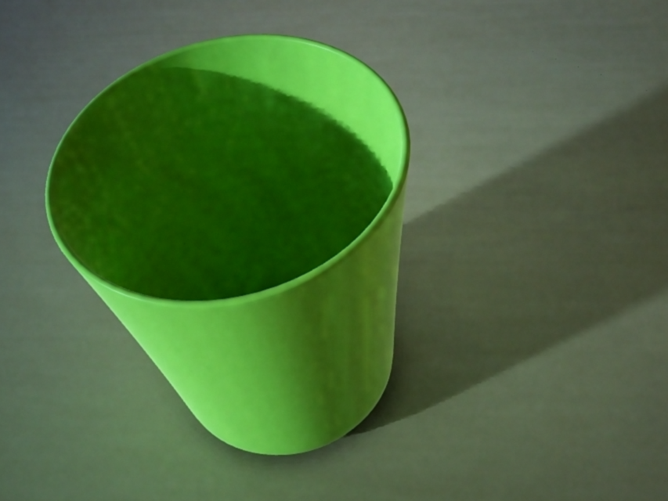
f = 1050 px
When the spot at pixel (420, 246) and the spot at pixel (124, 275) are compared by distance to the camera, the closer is the spot at pixel (124, 275).
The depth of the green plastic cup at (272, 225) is 0.280 meters.
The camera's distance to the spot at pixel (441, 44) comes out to 0.360 meters.
